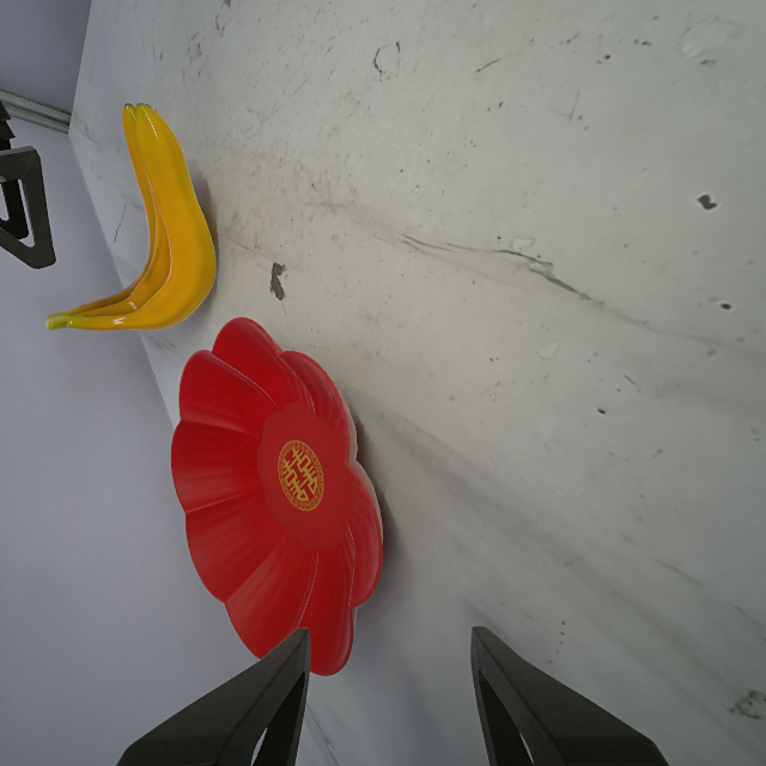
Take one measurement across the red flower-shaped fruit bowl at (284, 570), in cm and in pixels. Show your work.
Actual size ~ 25.0 cm
Opposite edges: (231, 319), (320, 675)
Size in the image = sqrt((320 - 231)**2 + (675 - 319)**2) = 367 px
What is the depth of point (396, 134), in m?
0.238
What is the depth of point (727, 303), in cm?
15.0
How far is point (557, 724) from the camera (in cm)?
8.1
